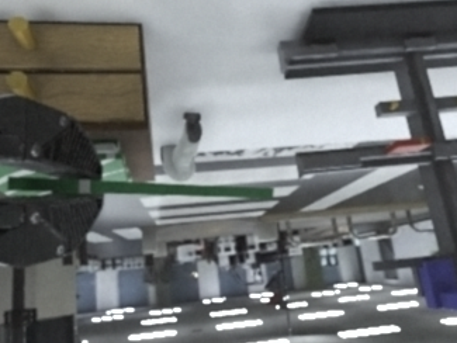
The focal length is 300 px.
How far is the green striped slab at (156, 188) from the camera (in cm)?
16.8
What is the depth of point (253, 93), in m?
0.479
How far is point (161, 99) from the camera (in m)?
0.467
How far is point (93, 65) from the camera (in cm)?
29.7
